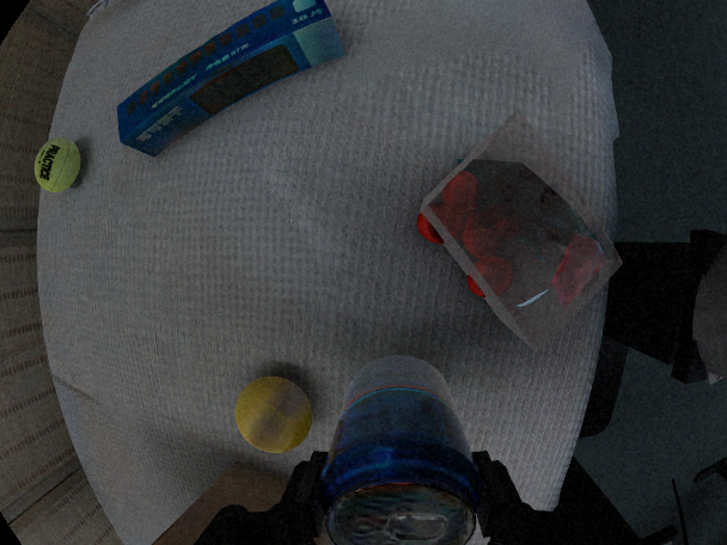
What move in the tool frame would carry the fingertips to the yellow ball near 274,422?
Left: 8.9 centimeters, down: 2.1 centimeters and forward: 6.8 centimeters.
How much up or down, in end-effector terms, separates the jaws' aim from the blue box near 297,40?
Up: 26.2 centimeters.
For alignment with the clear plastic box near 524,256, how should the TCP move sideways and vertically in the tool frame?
Right: 6.8 centimeters and up: 9.6 centimeters.
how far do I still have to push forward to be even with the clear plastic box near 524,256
Approx. 4.6 centimeters.
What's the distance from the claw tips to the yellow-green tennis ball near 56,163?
Approx. 43.4 centimeters.
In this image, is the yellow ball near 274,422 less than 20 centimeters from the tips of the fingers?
Yes.
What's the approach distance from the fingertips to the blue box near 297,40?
Approx. 8.5 centimeters.
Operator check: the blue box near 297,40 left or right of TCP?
Left.
